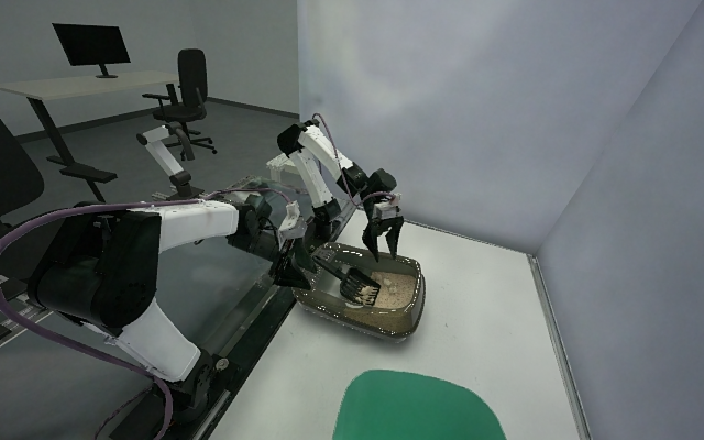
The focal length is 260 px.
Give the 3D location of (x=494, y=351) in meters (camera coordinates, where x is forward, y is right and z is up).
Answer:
(0.694, 0.374, -0.345)

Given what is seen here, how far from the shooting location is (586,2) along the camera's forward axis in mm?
670

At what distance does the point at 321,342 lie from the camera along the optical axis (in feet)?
2.20

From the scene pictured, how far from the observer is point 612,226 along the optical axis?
0.68 meters

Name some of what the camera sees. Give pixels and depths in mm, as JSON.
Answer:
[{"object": "black slotted litter scoop", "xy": [369, 281], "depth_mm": 819}]

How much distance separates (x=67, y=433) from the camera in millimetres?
483

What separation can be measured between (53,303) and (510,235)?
122.5 centimetres

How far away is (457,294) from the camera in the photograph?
2.756 ft

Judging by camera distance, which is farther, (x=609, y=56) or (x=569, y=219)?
(x=569, y=219)

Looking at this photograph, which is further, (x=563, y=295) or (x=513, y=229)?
(x=513, y=229)

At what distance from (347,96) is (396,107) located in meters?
0.20

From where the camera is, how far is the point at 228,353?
0.62 metres

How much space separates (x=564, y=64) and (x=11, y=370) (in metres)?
1.53

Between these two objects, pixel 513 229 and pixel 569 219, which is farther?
pixel 513 229

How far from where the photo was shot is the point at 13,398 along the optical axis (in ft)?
1.70

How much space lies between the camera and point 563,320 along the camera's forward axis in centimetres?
76.6

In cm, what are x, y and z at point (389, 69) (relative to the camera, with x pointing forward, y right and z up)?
(91.0, 13.1, 51.6)

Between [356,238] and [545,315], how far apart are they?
2.154ft
